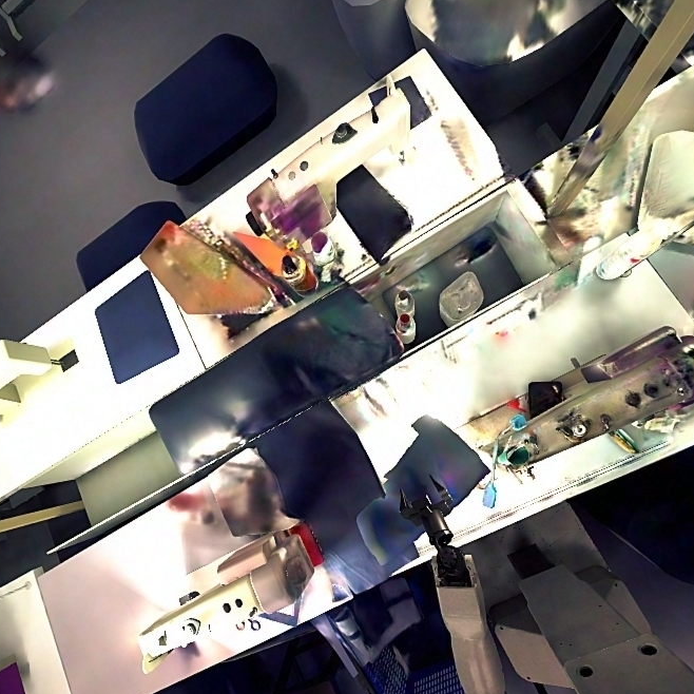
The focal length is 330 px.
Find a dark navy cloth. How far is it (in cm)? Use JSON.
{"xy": [307, 452], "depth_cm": 109.1}
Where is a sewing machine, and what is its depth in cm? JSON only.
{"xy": [215, 603], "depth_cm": 89.9}
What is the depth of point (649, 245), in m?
0.760
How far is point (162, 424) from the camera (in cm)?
120.1
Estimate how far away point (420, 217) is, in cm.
106.6
